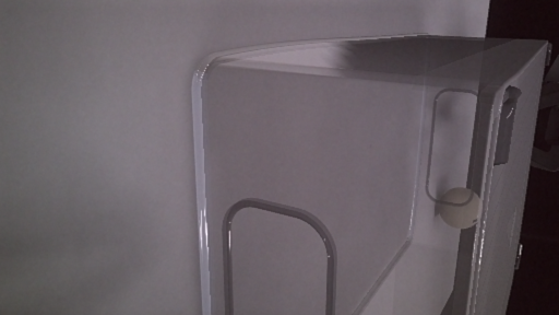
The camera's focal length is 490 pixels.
Operator: Work out how far the spot at pixel <428, 14> is from the camera's viewpoint. Roughly is fine.
Robot: 34 cm
Operator: Farther one, the spot at pixel <492, 1> or the spot at pixel <66, 273>?
Robot: The spot at pixel <492, 1>
Operator: how far is it the spot at pixel <428, 14> to the clear plastic bin at <405, 113>
Roughly is fine.
Robot: 27 cm
Operator: What's the distance to the clear plastic bin at <405, 113> from the camera position? Roughly is fine.
Robot: 10 cm
Operator: Say which is more distant from the camera: the spot at pixel <181, 252> or the spot at pixel <557, 186>.
Robot: The spot at pixel <557, 186>
